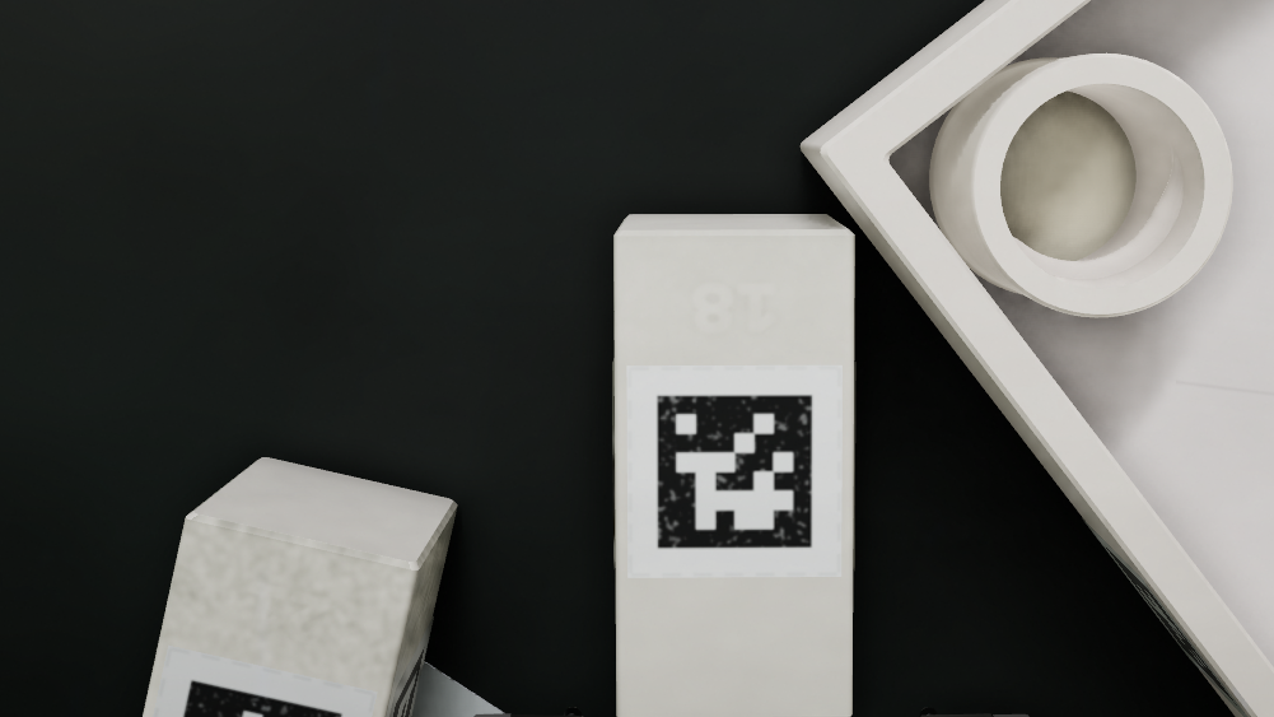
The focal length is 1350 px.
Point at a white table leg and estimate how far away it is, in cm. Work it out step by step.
Pixel: (704, 307)
Edges: (613, 517), (855, 517)
Apparent size = 855 - 613 = 242 px
True size ≈ 3.0 cm
Distance = focal length × true size / apparent size = 1350 × 3.0 / 242 = 16.7 cm
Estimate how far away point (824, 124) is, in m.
0.197
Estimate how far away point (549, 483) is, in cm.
20.0
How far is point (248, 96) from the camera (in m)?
0.196
